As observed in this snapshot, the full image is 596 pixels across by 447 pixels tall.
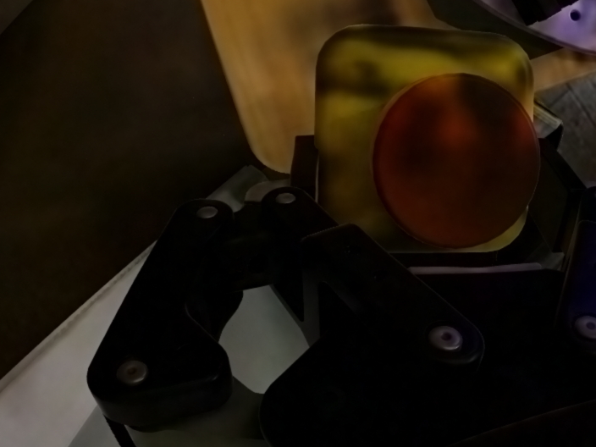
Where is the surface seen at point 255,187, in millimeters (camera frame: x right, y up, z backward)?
(-12, 10, -136)

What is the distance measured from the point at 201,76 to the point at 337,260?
4.155 ft

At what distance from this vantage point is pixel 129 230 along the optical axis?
138.3 centimetres

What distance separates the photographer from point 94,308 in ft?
1.336

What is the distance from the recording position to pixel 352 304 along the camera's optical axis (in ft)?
0.287

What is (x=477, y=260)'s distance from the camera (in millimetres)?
786

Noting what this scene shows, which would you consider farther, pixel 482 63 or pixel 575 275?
pixel 482 63

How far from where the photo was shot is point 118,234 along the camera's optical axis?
138.8 centimetres

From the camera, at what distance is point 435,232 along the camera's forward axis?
10.9 cm

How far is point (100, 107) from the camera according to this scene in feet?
4.278

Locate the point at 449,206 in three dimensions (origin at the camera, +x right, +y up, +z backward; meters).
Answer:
(0.033, 0.003, -0.107)

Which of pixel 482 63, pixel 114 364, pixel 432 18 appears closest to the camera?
pixel 114 364

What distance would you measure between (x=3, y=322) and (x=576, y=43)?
176.7 cm

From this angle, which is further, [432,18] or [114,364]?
[432,18]

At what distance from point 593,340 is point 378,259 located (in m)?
0.041

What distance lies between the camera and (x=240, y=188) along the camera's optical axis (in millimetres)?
1043

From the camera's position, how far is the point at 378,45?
5.46 inches

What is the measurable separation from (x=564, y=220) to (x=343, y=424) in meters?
0.094

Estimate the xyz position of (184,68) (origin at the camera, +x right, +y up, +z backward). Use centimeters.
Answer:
(-30.5, 40.3, -126.6)

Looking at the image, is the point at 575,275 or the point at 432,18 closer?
the point at 575,275

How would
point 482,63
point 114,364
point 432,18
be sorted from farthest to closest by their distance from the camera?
point 432,18 → point 482,63 → point 114,364
